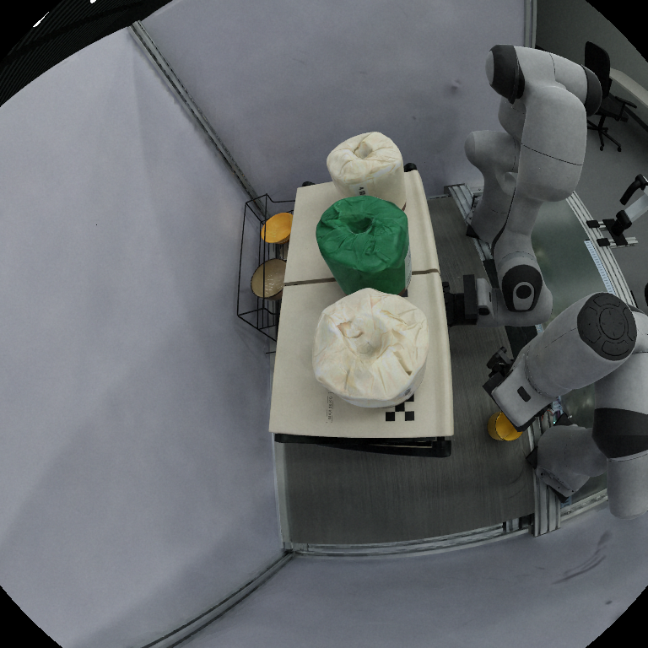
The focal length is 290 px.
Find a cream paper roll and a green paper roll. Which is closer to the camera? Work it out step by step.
Cream paper roll: at (377, 352), depth: about 27.4 cm
Green paper roll: at (353, 251), depth: about 31.3 cm
Compare the depths: 27.4 < 31.3
Answer: cream paper roll
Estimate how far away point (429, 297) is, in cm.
38.6
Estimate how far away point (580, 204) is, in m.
0.777
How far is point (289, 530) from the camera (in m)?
0.694
